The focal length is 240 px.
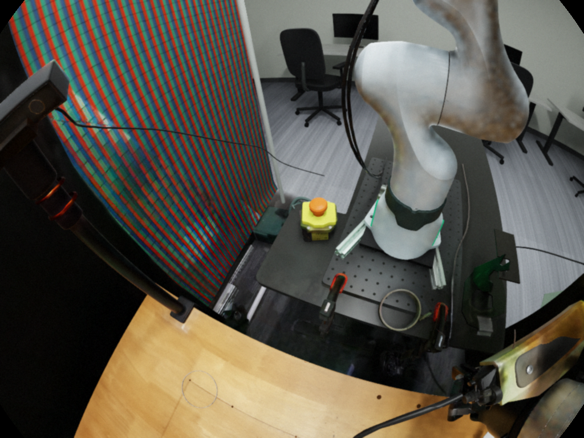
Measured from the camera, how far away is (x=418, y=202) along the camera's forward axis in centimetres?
35.2

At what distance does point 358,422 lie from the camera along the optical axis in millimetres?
292

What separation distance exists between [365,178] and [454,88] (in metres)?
0.466

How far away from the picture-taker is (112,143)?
1.741 feet

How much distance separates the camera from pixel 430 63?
8.01 inches

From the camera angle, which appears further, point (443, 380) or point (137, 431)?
point (443, 380)

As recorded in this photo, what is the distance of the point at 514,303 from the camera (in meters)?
1.021

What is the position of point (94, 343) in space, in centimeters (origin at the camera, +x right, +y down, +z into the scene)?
(-53.4, 33.6, 42.6)

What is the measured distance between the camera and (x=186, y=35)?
626 millimetres

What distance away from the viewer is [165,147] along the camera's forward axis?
0.734m

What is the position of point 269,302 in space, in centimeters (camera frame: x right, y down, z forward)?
(-13.2, 49.1, 133.8)

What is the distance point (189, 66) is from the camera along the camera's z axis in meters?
0.701

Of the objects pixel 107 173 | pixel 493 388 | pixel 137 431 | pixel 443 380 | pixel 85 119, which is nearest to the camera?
pixel 493 388

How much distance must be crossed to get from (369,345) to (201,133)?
1233 millimetres

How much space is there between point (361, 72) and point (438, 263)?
40.7 cm

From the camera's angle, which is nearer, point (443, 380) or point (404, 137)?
point (404, 137)

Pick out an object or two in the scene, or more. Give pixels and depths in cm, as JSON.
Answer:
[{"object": "stop button", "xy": [322, 220], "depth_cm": 52.5}, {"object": "wide hollow ring", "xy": [418, 314], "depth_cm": 38.3}]

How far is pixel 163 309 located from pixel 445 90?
2.141 feet
